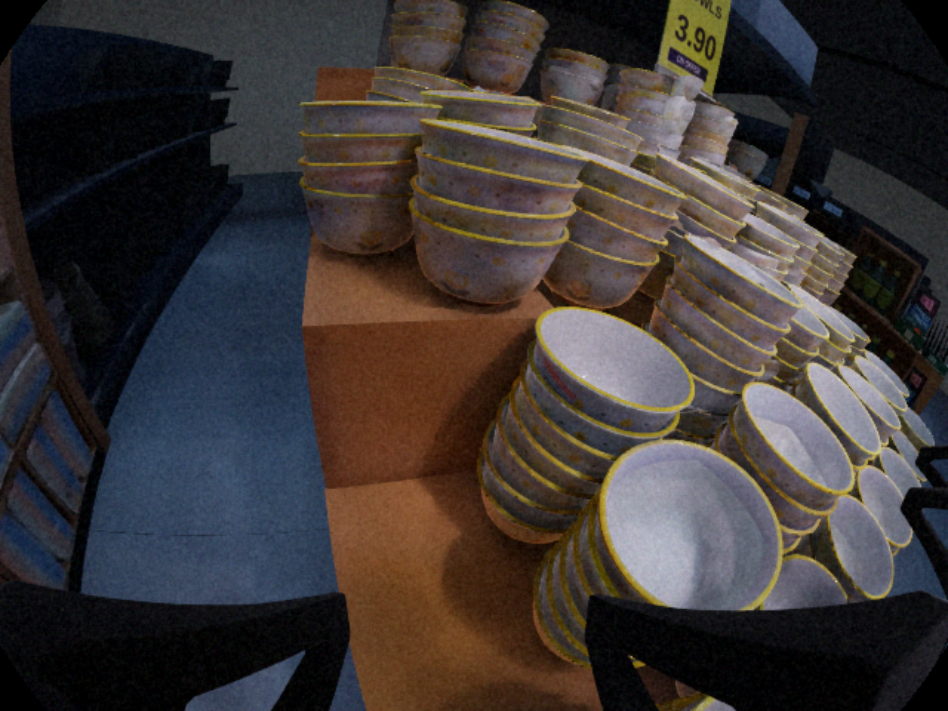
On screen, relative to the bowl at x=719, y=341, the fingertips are lower.
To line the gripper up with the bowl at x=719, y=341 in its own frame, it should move 18.3 cm to the right and 9.2 cm up.
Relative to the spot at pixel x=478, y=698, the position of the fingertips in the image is higher.
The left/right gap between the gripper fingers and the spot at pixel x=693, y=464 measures 14.4 cm to the right.
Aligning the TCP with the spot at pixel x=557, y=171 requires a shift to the right.
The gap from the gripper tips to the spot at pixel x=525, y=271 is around 21.1 cm.
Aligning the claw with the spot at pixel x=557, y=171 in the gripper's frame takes 5.2 cm to the right and 18.7 cm up.
